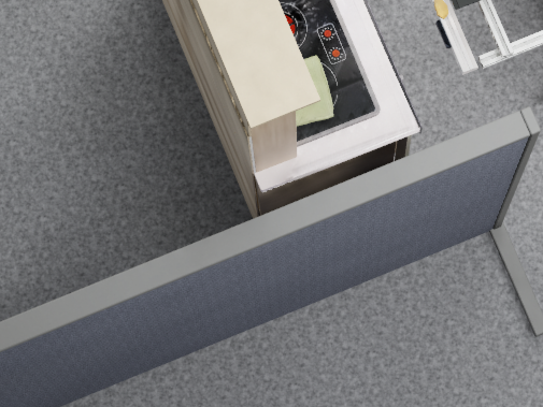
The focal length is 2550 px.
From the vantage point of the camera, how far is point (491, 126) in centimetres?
396.4

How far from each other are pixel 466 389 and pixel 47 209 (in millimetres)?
865

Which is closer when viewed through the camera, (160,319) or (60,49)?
(160,319)

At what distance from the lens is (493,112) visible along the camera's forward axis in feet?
16.010

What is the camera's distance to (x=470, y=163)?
13.125ft

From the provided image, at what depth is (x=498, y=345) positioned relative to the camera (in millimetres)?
4799

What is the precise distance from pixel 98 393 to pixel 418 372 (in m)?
0.605

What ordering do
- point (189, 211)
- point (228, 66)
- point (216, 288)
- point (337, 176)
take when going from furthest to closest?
1. point (189, 211)
2. point (337, 176)
3. point (216, 288)
4. point (228, 66)

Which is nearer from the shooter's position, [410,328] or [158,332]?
[158,332]

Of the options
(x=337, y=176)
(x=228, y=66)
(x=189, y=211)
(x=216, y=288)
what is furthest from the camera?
(x=189, y=211)

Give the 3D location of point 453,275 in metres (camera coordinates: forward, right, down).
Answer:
(4.825, 0.345, 0.137)

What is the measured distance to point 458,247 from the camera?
15.860 feet

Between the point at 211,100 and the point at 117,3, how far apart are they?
17.21 inches

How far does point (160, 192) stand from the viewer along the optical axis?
4864 millimetres

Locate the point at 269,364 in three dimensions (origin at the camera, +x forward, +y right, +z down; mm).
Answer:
(4801, -4, 304)

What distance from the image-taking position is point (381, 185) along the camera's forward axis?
12.960ft

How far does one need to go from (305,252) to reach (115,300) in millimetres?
408

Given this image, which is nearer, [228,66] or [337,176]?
[228,66]

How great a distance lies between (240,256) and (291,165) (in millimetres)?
299

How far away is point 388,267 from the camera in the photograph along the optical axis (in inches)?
187.47

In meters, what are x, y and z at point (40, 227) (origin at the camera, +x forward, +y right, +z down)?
(4.856, -0.441, 0.045)

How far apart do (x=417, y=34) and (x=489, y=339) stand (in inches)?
23.92

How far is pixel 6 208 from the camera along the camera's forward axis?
486.4 cm
